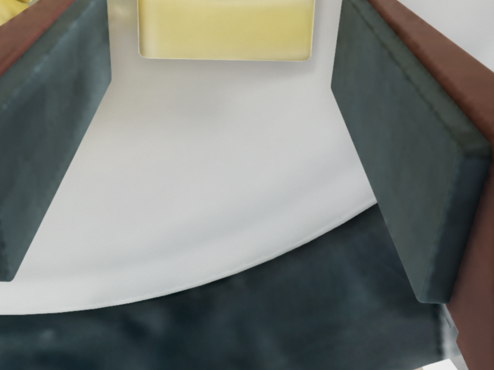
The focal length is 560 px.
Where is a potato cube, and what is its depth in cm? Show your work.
Location: (204, 25)
Endpoints: (137, 17), (313, 21)
Span in the image = √((313 - 137)² + (21 - 17)²) = 176 px
Actual span ≈ 3.3 cm
Depth = focal length · actual span / span in the image = 560 · 3.3 / 176 = 10.5 cm
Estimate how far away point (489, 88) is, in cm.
6.1
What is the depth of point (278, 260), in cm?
15.1
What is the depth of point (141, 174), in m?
0.139
